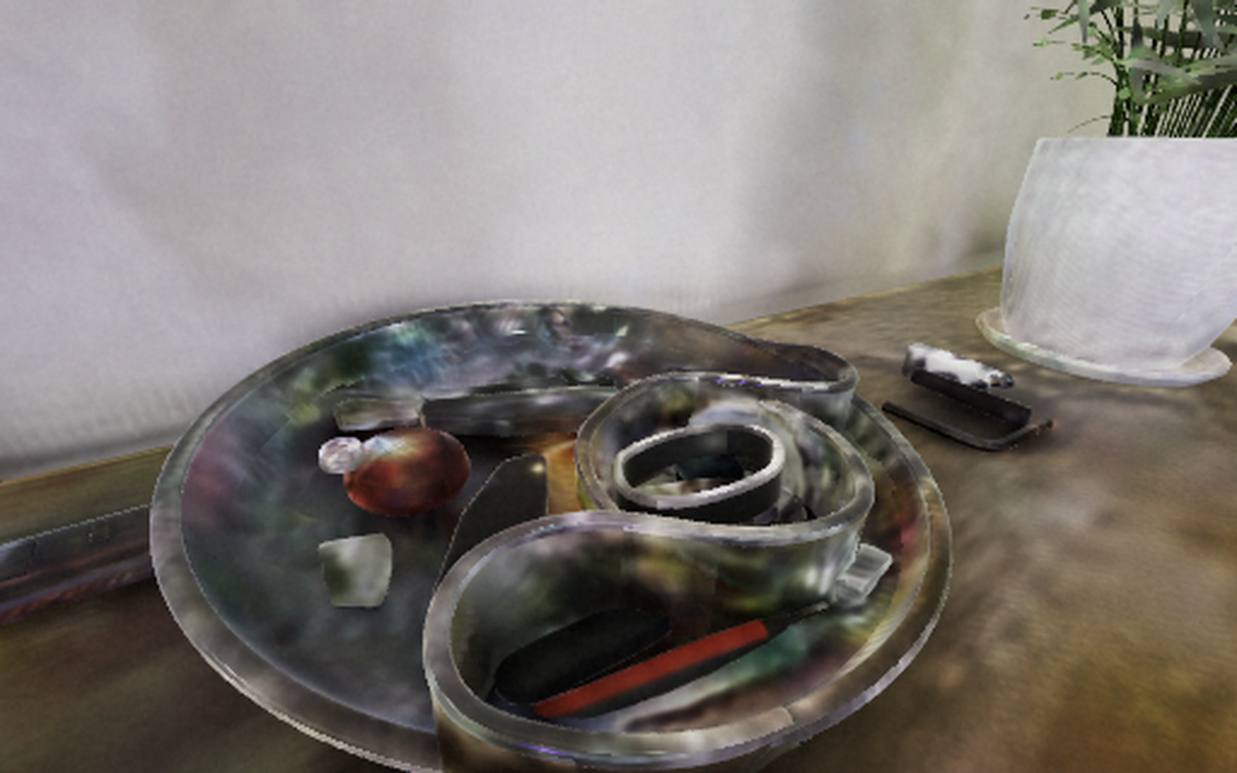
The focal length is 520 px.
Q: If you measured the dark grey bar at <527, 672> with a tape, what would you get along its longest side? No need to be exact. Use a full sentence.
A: Tip to tip, the dark grey bar at <527, 672> measures about 2 inches.
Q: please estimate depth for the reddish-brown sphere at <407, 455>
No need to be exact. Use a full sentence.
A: The reddish-brown sphere at <407, 455> sits 8 inches from the camera.
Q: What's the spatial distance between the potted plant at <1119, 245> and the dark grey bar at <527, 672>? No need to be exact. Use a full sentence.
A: The segment joining the potted plant at <1119, 245> and the dark grey bar at <527, 672> has a length of 18 inches.
